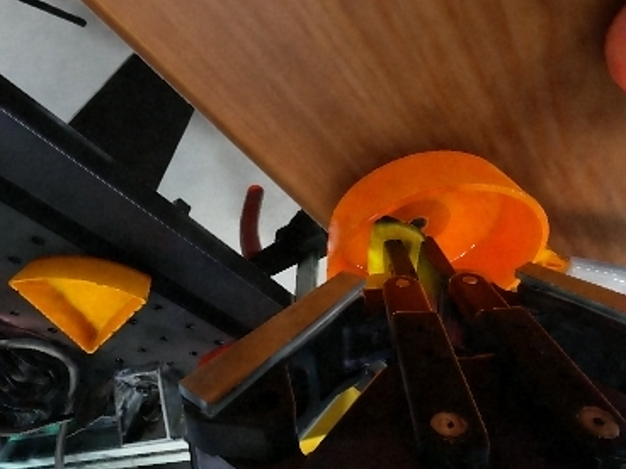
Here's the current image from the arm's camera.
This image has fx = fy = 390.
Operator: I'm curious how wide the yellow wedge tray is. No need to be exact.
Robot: 0.05 m.
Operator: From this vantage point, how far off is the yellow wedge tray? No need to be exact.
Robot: 0.22 m.
